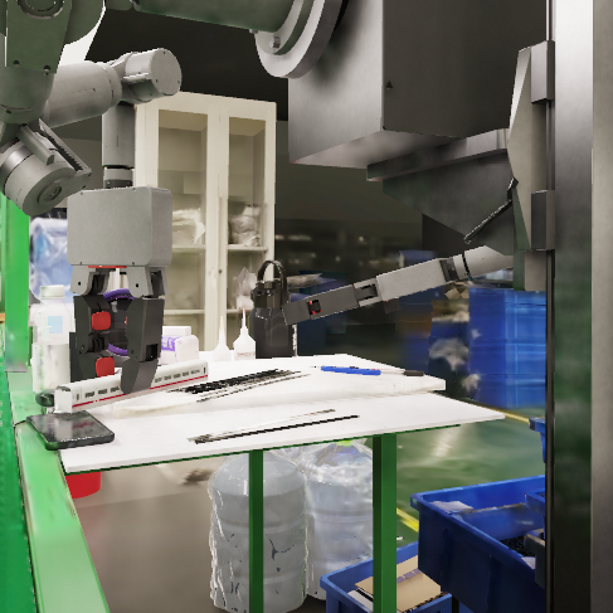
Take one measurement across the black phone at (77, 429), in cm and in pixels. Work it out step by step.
True size ≈ 8.5 cm
Edges: (34, 434), (105, 426)
Size in pixels = sqrt((105 - 34)^2 + (434 - 426)^2) = 71 px
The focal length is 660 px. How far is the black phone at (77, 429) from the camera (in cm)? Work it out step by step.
Distance = focal length * true size / size in pixels = 660 * 8.5 / 71 = 79.0 cm
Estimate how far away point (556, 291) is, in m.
0.462
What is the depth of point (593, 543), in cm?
43.6
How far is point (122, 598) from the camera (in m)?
1.928
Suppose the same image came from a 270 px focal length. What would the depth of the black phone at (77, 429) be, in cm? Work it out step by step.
Distance = focal length * true size / size in pixels = 270 * 8.5 / 71 = 32.3 cm
